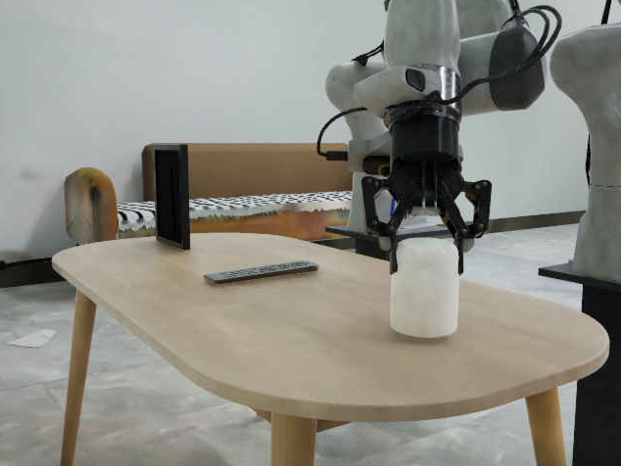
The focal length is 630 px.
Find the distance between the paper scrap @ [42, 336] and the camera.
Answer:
211.1 centimetres
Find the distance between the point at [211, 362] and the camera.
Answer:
59.7 centimetres
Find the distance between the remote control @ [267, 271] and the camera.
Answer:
96.3 centimetres
